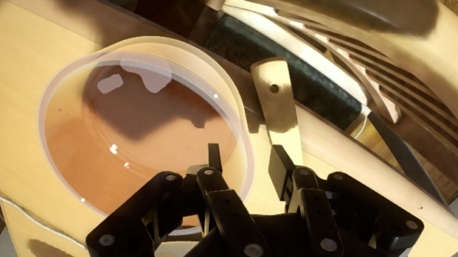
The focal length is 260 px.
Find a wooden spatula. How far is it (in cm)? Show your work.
Position in the image: (284, 117)
Opposite edges: (264, 116), (295, 109)
Apparent size = √((295 − 264)² + (116 − 109)²) = 32 px
Real size ≈ 2.5 cm
Distance from the camera = focal length × real size ÷ apparent size = 260 × 2.5 ÷ 32 = 20.3 cm
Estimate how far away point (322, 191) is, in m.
0.10
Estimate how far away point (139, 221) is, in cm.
8.6
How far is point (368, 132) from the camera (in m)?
1.06
